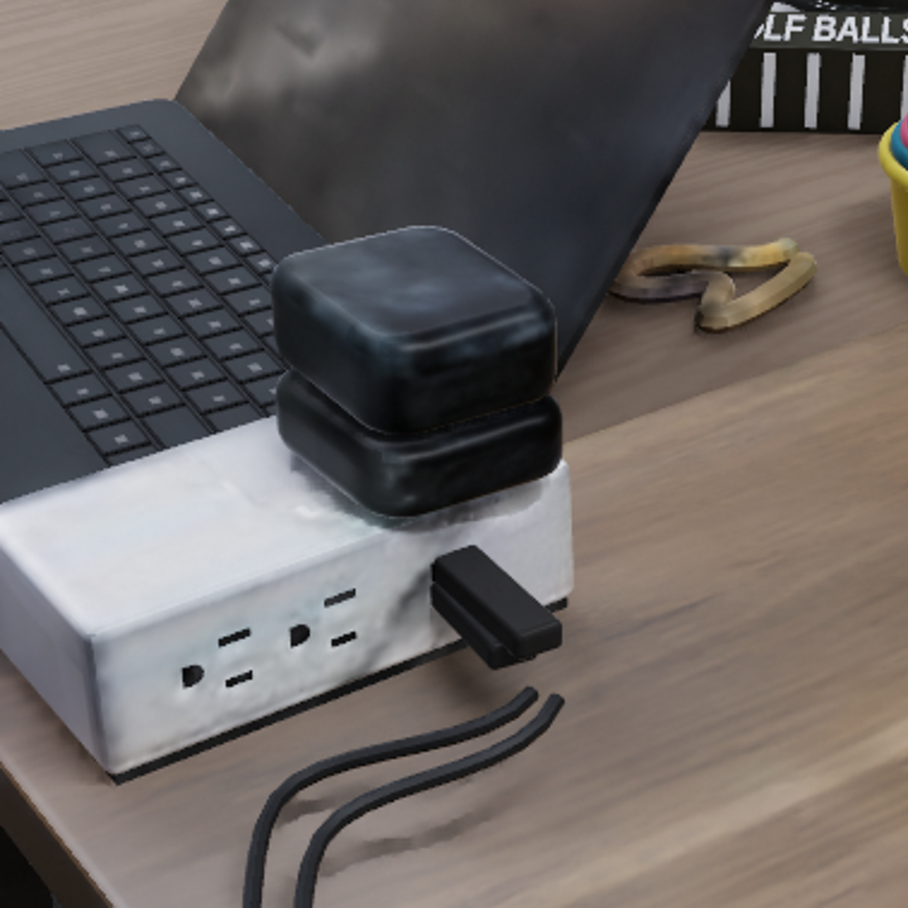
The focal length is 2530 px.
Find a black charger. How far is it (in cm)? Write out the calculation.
Location: (423, 363)
Endpoints: (286, 359), (547, 299)
Span in pixels = √((547 − 286)² + (359 − 299)²) = 268 px
Actual span ≈ 7.2 cm
Depth = focal length × actual span ÷ span in pixels = 2530 × 7.2 ÷ 268 = 68.0 cm
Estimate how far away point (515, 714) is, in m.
0.623
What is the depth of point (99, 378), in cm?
88.9
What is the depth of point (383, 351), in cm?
63.4
